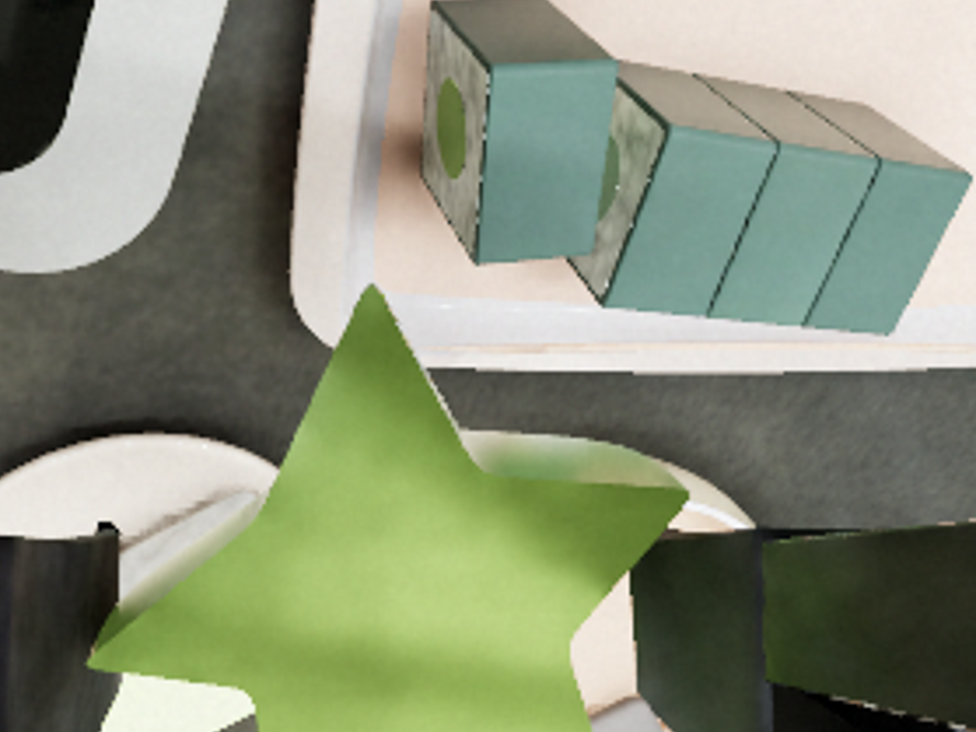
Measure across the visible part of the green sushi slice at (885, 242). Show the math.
Physical size ≈ 4.4 cm
Endpoints: (876, 112), (892, 332)
Size in pixels = √((892 − 876)² + (332 − 112)²) = 221 px
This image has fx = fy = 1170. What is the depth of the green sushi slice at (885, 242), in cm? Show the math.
Depth = focal length × physical size ÷ size in pixels = 1170 × 4.4 ÷ 221 = 23.3 cm
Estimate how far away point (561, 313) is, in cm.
25.5
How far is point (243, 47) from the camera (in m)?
0.21
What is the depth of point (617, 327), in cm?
25.9
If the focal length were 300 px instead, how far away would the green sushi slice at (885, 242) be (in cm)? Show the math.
Depth = focal length × physical size ÷ size in pixels = 300 × 4.4 ÷ 221 = 6.0 cm
